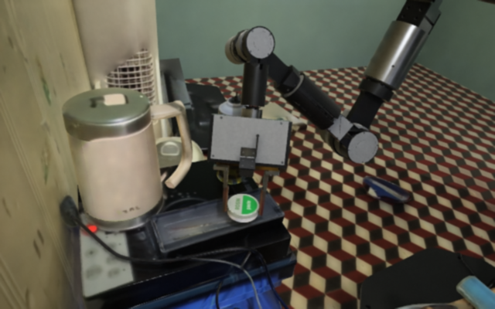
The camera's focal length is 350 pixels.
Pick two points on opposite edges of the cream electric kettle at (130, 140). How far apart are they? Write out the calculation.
Physical size ≈ 26.3 cm
Edge pixels: (118, 87), (148, 221)
Size in pixels = √((148 - 118)² + (221 - 87)²) = 137 px
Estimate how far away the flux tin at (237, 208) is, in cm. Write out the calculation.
Physical size ≈ 5.9 cm
Edge pixels: (226, 208), (259, 208)
Size in pixels = 259 - 226 = 33 px
Distance from the camera = focal length × physical size / size in pixels = 350 × 5.9 / 33 = 62.6 cm
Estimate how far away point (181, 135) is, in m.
0.698
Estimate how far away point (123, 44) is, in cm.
146.4
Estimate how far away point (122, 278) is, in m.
0.590
